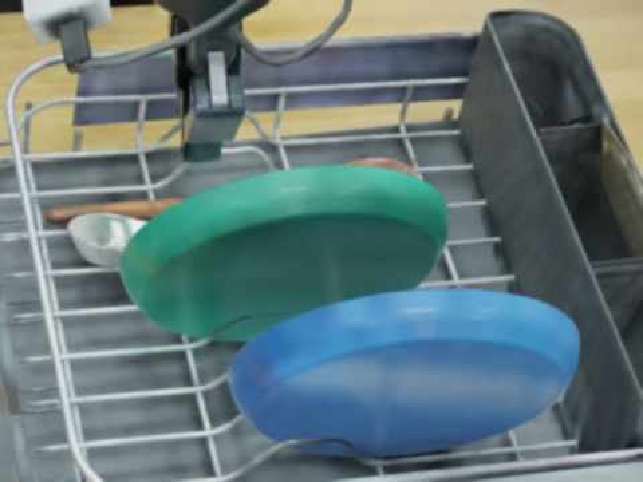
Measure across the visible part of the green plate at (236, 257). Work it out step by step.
Real size ~ 17.7 cm
Edge pixels: (130, 295), (443, 197)
Apparent size = sqrt((443 - 130)**2 + (295 - 197)**2) = 328 px
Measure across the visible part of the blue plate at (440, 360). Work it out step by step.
Real size ~ 17.8 cm
Edge pixels: (233, 397), (579, 347)
Apparent size = sqrt((579 - 233)**2 + (397 - 347)**2) = 350 px
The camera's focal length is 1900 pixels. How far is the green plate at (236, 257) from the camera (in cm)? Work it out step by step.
Depth = focal length * real size / apparent size = 1900 * 17.7 / 328 = 102.5 cm
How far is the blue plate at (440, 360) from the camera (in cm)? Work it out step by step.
Depth = focal length * real size / apparent size = 1900 * 17.8 / 350 = 96.6 cm
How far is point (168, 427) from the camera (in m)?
1.091
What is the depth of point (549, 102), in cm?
120.0
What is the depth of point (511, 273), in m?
1.168
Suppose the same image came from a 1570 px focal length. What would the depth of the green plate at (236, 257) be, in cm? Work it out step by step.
Depth = focal length * real size / apparent size = 1570 * 17.7 / 328 = 84.7 cm
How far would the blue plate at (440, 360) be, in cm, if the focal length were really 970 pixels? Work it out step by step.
Depth = focal length * real size / apparent size = 970 * 17.8 / 350 = 49.3 cm
